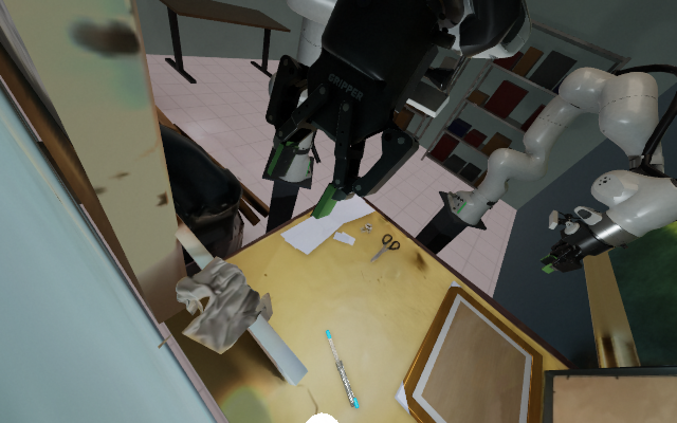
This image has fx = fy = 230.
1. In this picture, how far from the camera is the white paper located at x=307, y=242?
0.800m.
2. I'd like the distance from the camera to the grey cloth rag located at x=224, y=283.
0.282m.
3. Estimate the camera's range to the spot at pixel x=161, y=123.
1.144m.
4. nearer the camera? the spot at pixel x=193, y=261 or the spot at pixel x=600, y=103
The spot at pixel x=600, y=103.
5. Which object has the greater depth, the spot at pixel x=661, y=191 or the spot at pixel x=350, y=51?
The spot at pixel x=661, y=191.
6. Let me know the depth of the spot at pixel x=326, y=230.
0.870m.
